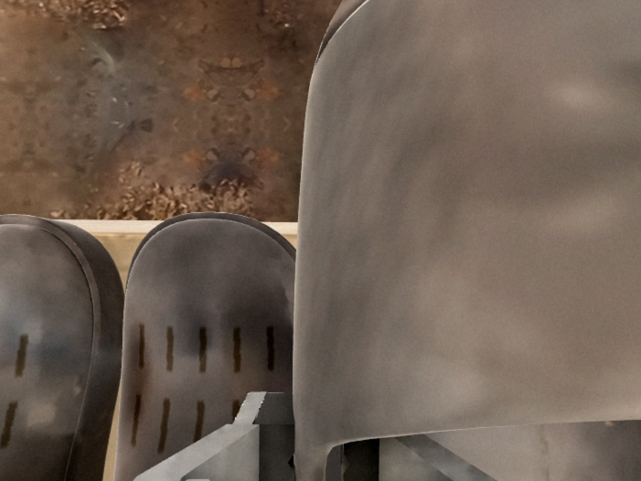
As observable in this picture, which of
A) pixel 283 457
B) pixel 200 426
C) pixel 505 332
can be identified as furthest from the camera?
pixel 200 426

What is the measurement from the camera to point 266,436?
6.5cm

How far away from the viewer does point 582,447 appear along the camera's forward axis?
0.268 feet

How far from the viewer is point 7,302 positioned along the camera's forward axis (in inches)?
5.98

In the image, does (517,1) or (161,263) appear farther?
(161,263)

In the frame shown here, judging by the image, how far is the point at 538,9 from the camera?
0.04 metres

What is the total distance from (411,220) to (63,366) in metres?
0.21

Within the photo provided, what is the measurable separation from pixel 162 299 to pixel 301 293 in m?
0.11

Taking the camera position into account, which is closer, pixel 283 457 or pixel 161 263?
pixel 283 457

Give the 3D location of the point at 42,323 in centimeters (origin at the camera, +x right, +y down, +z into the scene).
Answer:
(-15.0, 4.5, 15.6)

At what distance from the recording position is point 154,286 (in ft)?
0.50

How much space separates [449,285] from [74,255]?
21.3 centimetres

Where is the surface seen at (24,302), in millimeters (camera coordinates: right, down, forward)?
(-157, 33, 154)

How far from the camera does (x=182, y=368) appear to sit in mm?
142

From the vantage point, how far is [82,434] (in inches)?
6.59

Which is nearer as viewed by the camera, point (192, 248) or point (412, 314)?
point (412, 314)

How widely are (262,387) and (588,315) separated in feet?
0.46

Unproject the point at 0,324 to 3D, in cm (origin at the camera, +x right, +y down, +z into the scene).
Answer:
(-16.5, 4.3, 15.0)

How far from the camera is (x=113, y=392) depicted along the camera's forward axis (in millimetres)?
189

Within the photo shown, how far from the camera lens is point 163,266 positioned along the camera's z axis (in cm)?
15.3

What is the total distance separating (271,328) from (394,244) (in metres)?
0.12

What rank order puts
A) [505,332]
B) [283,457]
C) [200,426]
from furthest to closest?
[200,426]
[283,457]
[505,332]
